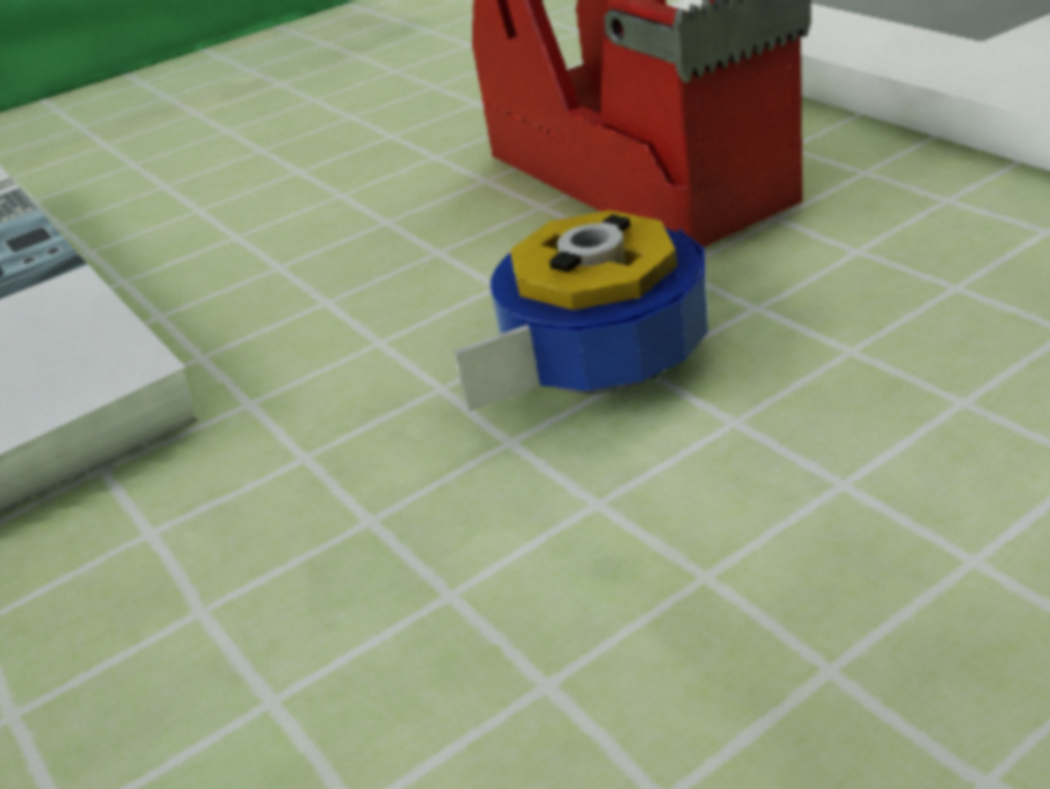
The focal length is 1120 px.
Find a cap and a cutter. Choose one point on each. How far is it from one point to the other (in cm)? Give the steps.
Cap: pixel (535, 268), depth ≈ 32.0 cm
Cutter: pixel (689, 49), depth ≈ 34.5 cm
Gap in the image plane ≈ 8.5 cm
Depth gap = 34.5 - 32.0 = 2.5 cm
Distance = √(gap in the image plane² + depth gap²) = √(8.5² + 2.5²) = 8.9 cm
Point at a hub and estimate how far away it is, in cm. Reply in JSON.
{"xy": [602, 249], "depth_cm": 31.6}
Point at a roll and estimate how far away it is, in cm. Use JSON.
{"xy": [645, 352], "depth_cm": 31.0}
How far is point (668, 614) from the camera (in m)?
0.258
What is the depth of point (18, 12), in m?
0.593
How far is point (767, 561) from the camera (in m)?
0.268
